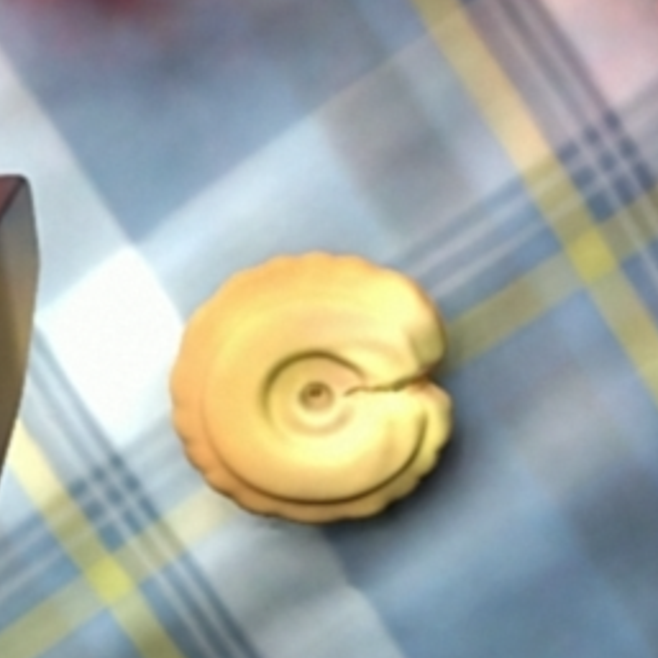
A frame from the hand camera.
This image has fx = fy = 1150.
**Question:** How far into the scene is the small tart at pixel [303, 364], counting from the camera?
[A] 3.6 inches
[B] 2.0 inches
[C] 6.6 inches
**Answer:** [C] 6.6 inches

**Question:** What distance separates the point at [643, 385] from the camera?
[A] 4.0 inches
[B] 7.1 inches
**Answer:** [B] 7.1 inches

**Question:** Can you tell how far the point at [416, 172] is from the camera?
[A] 6.6 inches
[B] 3.0 inches
**Answer:** [A] 6.6 inches

**Question:** what is distance of the point at [124, 272] to the camera
[A] 13.2 inches
[B] 3.4 inches
[C] 6.7 inches
[D] 1.7 inches
**Answer:** [C] 6.7 inches

**Question:** Quick one: depth of the point at [39, 354]?
[A] 6.8 inches
[B] 14.7 inches
[C] 3.2 inches
[D] 31.5 inches
**Answer:** [A] 6.8 inches

**Question:** Let me know whether the point at [131, 590] is farther from the camera than 3 inches.
[A] Yes
[B] No
**Answer:** [A] Yes

**Question:** depth of the point at [103, 459]
[A] 10.6 inches
[B] 6.9 inches
**Answer:** [B] 6.9 inches

**Question:** In three-dimensional space, how far apart are the point at [416, 172] and the small tart at pixel [303, 364]?
[A] 1.3 inches
[B] 5.9 inches
[C] 12.8 inches
[D] 2.8 inches
**Answer:** [A] 1.3 inches

